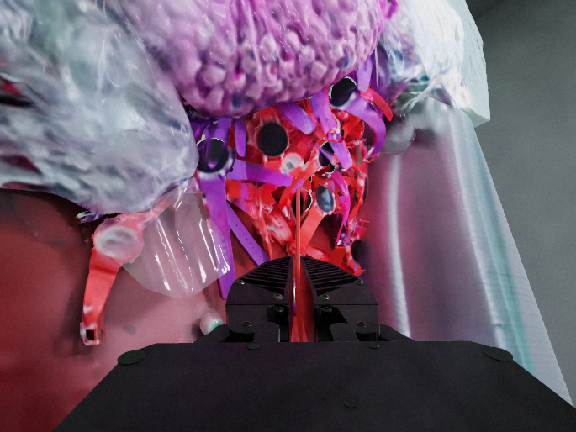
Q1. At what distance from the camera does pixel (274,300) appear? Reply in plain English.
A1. Approximately 12.8 cm.

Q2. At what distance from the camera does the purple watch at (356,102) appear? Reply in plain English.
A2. Approximately 39.3 cm.

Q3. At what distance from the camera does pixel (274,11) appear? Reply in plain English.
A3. Approximately 28.2 cm.

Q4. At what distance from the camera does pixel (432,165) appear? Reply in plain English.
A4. Approximately 43.3 cm.

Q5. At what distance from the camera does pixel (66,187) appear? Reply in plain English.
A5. Approximately 24.8 cm.

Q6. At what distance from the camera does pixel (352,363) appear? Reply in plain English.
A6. Approximately 6.7 cm.

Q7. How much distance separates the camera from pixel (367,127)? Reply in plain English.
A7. It's roughly 52.4 cm from the lens.

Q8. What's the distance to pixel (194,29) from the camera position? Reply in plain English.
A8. Somewhere near 23.7 cm.

